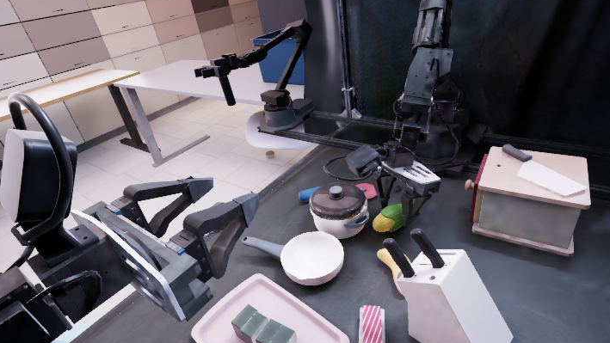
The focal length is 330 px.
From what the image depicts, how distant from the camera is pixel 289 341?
45.7cm

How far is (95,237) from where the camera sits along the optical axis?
0.708 feet

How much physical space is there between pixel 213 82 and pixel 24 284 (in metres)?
1.97

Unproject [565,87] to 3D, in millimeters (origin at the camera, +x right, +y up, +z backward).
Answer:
(587, 191, -751)

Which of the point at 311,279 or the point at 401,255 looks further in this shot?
the point at 311,279

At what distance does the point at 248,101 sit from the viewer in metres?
1.64

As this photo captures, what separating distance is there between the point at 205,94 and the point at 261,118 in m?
0.55

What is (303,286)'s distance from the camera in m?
0.58

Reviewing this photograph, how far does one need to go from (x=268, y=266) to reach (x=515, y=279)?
1.360ft

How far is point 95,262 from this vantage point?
21.9cm

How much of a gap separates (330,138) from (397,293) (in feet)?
1.84

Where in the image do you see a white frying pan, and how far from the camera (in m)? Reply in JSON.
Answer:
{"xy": [311, 250], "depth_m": 0.644}

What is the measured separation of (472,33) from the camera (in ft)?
2.88

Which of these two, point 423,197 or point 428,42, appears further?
point 423,197

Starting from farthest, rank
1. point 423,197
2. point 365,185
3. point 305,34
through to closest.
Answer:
point 305,34 → point 365,185 → point 423,197

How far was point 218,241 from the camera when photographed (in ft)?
0.88

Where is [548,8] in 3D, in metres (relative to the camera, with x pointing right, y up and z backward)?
(0.527, 0.355, -0.718)

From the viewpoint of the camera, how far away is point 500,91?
2.805ft
